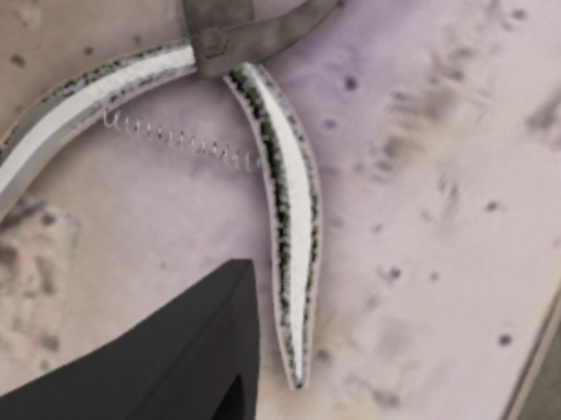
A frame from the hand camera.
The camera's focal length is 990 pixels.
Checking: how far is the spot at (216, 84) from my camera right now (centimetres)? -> 34.0 cm
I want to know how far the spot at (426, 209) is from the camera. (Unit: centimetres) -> 32.3 cm
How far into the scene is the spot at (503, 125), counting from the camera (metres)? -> 0.326 m
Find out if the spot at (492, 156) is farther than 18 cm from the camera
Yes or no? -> yes
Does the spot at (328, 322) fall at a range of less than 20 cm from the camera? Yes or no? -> no
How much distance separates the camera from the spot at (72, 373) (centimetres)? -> 7.8 cm
